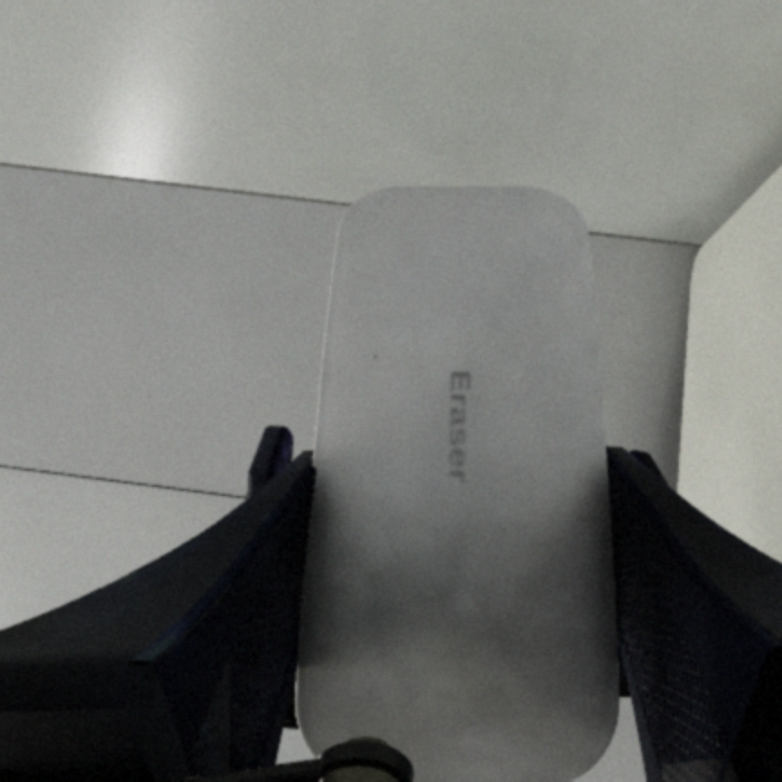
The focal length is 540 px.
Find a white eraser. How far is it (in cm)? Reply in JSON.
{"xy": [435, 364], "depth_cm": 11.3}
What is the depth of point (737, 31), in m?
0.372
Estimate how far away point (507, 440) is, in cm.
10.8
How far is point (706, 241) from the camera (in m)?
0.643
